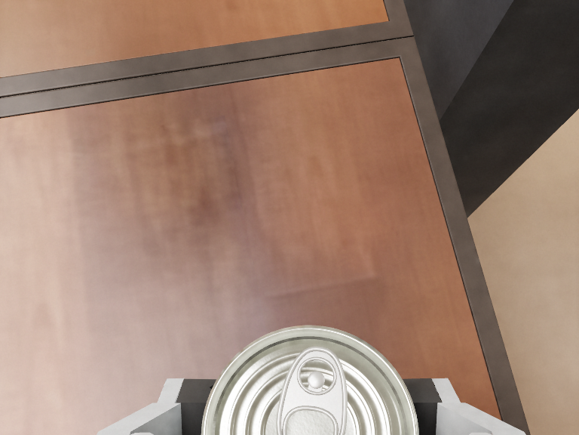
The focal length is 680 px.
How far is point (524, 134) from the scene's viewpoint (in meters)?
0.65

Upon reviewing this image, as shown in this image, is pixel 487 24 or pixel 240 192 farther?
pixel 487 24

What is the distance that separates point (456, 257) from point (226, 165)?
0.12 meters

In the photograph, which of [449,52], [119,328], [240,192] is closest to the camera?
[119,328]

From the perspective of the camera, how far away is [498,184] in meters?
0.80

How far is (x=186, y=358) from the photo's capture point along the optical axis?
30.0 cm

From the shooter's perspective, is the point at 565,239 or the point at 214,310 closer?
the point at 214,310

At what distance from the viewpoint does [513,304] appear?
3.538 feet

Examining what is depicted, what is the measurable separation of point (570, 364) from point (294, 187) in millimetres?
880

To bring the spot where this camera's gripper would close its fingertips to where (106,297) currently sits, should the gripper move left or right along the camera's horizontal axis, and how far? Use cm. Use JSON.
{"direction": "left", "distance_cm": 8.7}

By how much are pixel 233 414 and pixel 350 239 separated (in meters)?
0.16

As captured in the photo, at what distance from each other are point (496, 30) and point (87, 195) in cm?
28.8

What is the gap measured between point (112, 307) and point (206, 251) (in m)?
0.05

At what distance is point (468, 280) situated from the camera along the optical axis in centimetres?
31.8

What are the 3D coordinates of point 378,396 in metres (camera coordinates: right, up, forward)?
(0.023, -0.045, 0.172)

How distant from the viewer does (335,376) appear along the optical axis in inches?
6.84

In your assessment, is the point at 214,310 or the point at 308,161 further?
the point at 308,161

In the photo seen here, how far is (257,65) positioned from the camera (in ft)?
1.13

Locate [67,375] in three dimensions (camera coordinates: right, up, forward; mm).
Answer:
(-96, -68, 295)

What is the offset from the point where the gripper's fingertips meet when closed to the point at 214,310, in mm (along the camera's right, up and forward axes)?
(-39, 12, 107)

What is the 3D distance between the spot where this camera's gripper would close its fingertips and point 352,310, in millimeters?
114

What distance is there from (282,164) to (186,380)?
0.517 feet

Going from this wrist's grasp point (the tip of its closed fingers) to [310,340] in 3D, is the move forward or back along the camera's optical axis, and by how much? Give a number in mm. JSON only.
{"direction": "back", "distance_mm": 22}

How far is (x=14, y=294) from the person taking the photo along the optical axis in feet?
1.00

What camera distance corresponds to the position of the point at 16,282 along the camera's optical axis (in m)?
0.31

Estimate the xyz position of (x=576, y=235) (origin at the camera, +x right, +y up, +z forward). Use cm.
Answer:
(47.2, -2.9, 112.1)

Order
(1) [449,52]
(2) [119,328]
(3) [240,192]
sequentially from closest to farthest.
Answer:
(2) [119,328] < (3) [240,192] < (1) [449,52]
